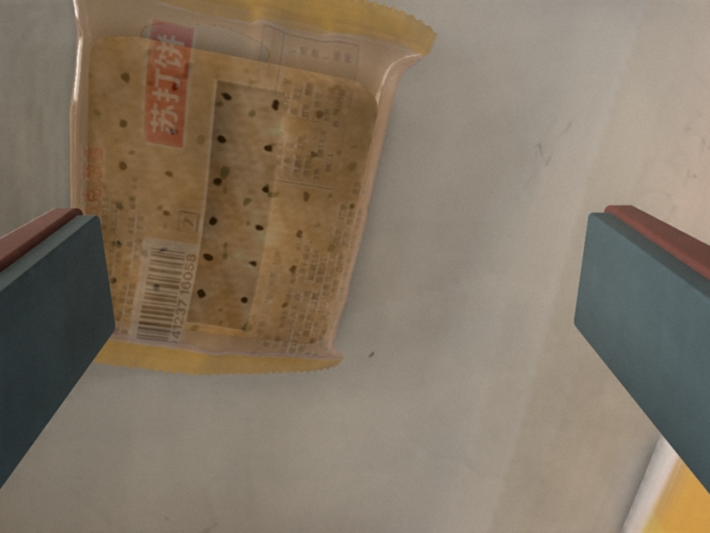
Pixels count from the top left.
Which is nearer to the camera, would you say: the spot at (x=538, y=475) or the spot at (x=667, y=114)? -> The spot at (x=667, y=114).
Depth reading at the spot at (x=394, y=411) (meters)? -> Roughly 0.195 metres.
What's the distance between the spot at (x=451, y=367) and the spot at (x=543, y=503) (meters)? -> Roughly 0.063 metres.
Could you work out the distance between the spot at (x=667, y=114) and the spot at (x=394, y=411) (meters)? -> Roughly 0.114 metres.
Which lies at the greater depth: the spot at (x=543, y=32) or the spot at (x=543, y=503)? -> The spot at (x=543, y=503).
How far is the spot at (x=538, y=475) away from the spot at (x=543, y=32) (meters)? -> Roughly 0.137 metres.
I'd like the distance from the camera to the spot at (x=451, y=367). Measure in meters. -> Roughly 0.192 metres.
